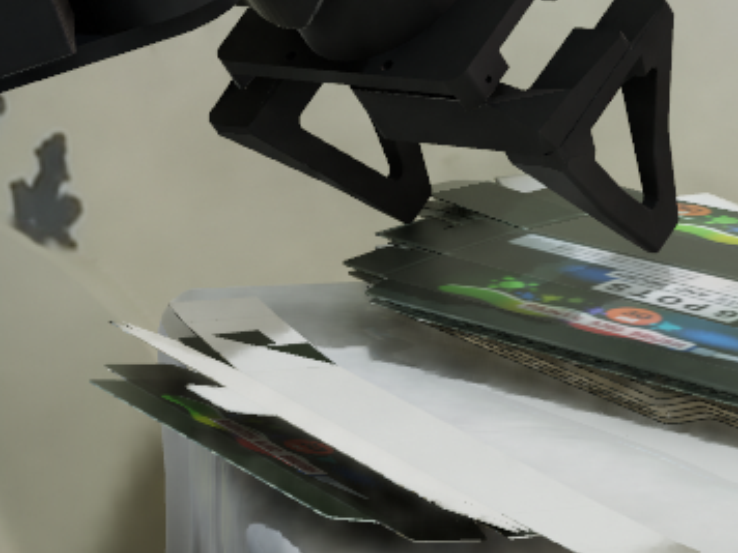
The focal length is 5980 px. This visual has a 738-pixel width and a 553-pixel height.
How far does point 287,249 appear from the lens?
197.1 cm

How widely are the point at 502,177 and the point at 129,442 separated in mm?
151

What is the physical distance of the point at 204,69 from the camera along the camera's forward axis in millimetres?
1947

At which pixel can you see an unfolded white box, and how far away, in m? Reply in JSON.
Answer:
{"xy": [367, 454], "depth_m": 1.672}

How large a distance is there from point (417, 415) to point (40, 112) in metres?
0.240

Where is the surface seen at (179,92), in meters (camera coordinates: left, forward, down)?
(0.062, 1.947, -0.060)

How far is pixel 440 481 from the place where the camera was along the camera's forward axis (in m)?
1.678

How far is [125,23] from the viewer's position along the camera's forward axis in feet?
5.556

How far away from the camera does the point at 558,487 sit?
168.0 centimetres

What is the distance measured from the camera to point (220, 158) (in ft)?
6.418

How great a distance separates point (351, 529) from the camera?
166.3 cm

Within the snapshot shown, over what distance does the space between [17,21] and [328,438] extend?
0.483 ft

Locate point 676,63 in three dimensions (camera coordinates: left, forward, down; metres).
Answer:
(-0.103, 1.995, -0.071)

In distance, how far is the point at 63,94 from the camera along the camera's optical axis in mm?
1935

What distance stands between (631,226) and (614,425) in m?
0.068
